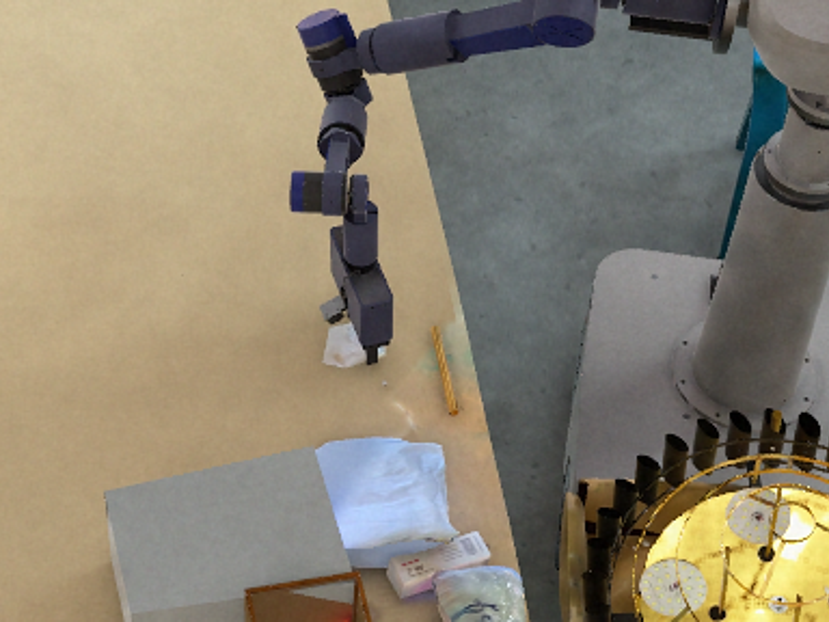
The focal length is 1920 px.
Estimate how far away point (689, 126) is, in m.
4.150
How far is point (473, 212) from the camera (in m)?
3.975
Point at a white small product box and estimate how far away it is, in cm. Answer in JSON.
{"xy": [409, 571], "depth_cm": 240.7}
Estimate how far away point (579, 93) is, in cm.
420.9
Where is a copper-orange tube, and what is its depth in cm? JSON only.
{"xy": [447, 381], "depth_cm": 263.8}
